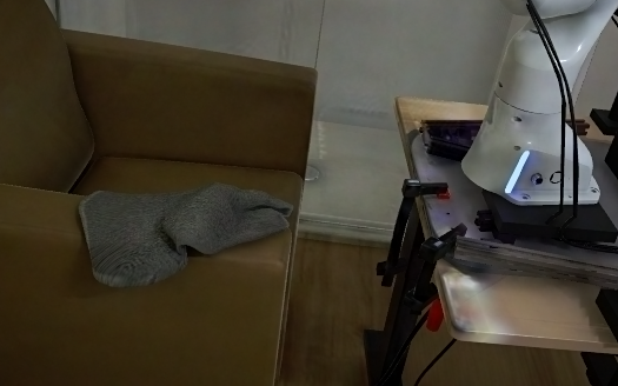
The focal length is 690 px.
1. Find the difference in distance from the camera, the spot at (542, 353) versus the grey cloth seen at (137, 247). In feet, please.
3.3
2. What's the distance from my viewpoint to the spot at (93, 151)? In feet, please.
5.6
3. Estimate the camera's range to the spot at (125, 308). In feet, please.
3.6
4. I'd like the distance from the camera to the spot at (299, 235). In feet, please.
7.5
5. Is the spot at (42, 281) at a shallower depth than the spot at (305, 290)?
Yes
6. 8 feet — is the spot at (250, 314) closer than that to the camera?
Yes
